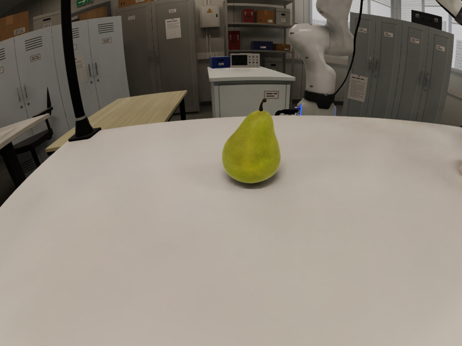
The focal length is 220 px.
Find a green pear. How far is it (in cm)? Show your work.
Position in the image: (250, 147)
Endpoints: (222, 149), (276, 136)
Apparent size = √((276 - 222)² + (149 - 136)²) = 56 px
True size ≈ 6.8 cm
Distance from the camera = focal length × true size / apparent size = 220 × 6.8 / 56 = 26.7 cm
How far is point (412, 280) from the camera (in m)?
0.137
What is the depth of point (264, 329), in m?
0.127
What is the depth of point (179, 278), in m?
0.165
